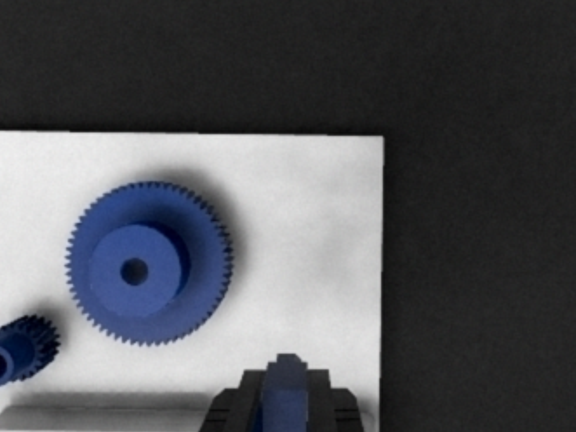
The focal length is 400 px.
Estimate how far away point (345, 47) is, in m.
0.17
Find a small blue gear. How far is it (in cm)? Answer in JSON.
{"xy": [25, 357], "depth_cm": 14.5}
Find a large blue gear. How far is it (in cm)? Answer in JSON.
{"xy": [134, 232], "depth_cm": 13.9}
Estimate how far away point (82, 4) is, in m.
0.17
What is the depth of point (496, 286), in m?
0.17
